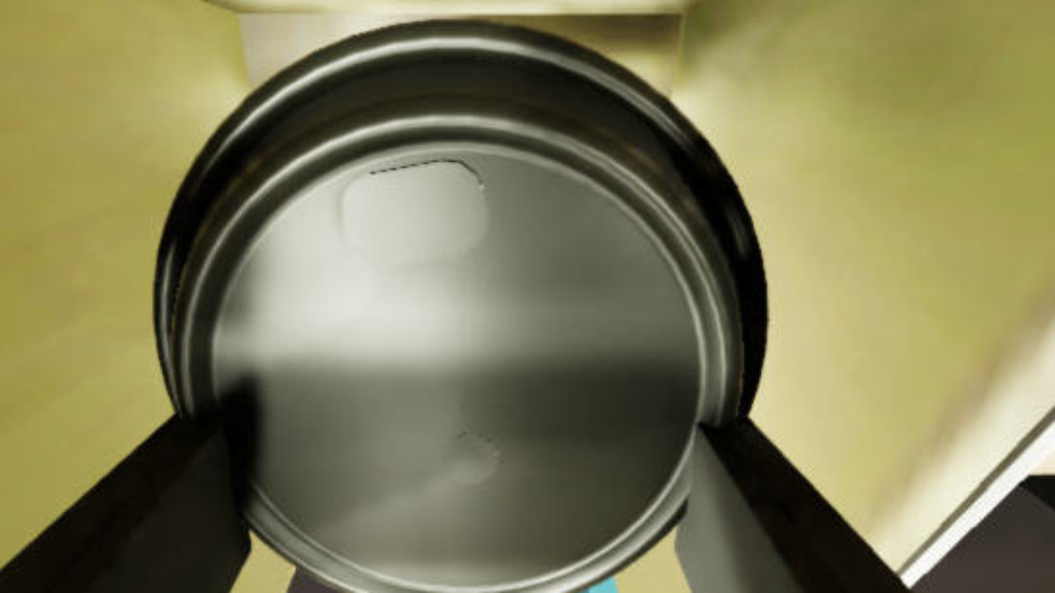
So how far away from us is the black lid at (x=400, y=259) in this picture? 7.0 cm
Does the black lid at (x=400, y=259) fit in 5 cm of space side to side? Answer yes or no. no
